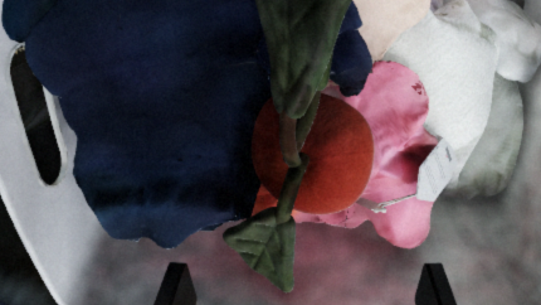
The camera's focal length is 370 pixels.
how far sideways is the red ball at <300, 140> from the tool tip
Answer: left by 0.3 cm
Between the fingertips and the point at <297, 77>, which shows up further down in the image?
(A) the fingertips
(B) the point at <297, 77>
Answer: (A) the fingertips
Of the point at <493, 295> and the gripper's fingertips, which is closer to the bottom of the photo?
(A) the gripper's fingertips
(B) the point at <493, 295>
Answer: (B) the point at <493, 295>
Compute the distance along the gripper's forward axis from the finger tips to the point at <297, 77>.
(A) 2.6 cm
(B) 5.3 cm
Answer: (B) 5.3 cm
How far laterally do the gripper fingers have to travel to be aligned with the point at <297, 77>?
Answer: left by 0.3 cm
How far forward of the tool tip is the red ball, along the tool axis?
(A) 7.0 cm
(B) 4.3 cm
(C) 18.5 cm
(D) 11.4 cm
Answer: (A) 7.0 cm
